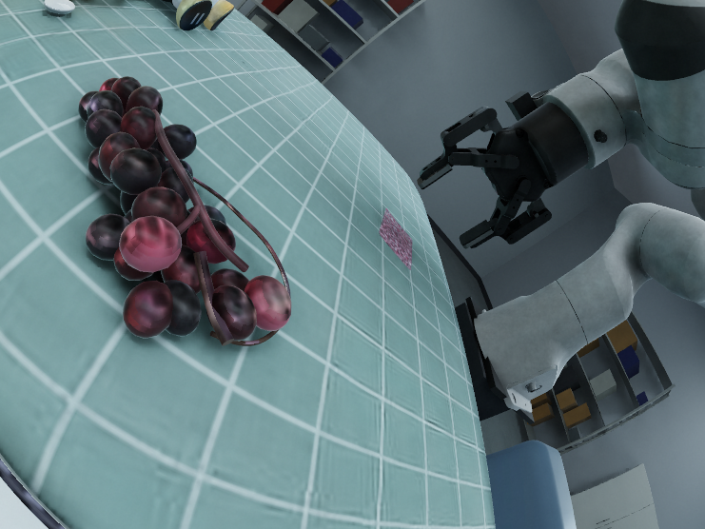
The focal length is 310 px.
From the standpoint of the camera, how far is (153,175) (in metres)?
0.092

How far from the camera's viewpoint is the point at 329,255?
22.1 centimetres

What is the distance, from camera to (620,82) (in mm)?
172

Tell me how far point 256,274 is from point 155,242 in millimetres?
78

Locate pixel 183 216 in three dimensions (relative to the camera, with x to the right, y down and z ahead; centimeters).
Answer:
(-5.9, -1.7, 9.5)

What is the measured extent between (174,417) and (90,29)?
27.0 cm

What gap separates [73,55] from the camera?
0.342 feet

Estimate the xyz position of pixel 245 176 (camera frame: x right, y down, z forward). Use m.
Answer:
(-0.071, -0.059, 0.192)

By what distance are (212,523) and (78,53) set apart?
261mm

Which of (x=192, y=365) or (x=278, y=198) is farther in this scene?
(x=278, y=198)

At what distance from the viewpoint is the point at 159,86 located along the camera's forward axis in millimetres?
163

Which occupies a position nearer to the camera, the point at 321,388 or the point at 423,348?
the point at 321,388

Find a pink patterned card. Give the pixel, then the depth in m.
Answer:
[395, 240], 0.352 m

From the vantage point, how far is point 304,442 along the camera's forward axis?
11.8 centimetres

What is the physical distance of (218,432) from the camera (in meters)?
0.093

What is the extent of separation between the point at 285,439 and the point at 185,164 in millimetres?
132

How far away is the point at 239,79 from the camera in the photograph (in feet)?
0.886

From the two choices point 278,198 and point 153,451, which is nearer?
point 153,451
